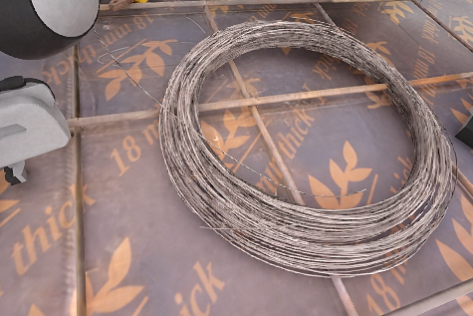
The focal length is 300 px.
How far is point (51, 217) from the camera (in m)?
0.331
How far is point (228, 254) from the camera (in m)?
0.334
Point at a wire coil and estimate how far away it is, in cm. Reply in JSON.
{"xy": [254, 206], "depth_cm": 33.0}
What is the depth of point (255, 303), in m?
0.307
